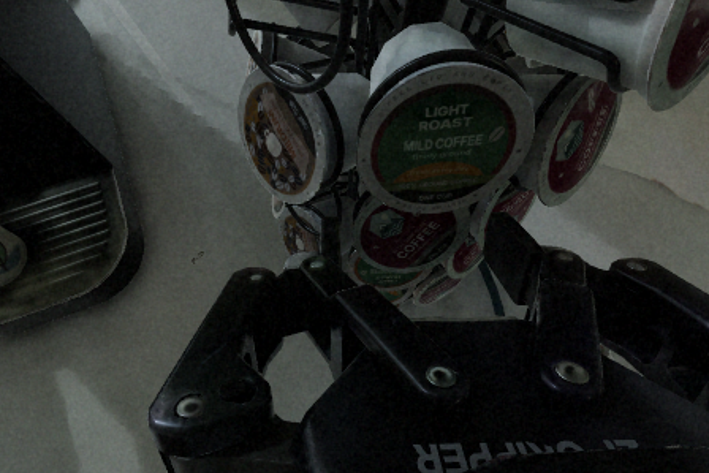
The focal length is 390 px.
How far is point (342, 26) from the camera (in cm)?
8.7
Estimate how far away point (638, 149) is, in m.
0.44
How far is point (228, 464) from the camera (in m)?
0.08
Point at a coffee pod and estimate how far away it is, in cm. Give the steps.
Position in the image: (453, 136)
Endpoints: (381, 202), (507, 76)
Size in the image = √((507 - 381)² + (202 - 76)²) = 178 px
Physical size ≈ 4.9 cm
Distance from the camera = focal length × physical size / size in the image = 390 × 4.9 / 178 = 10.7 cm
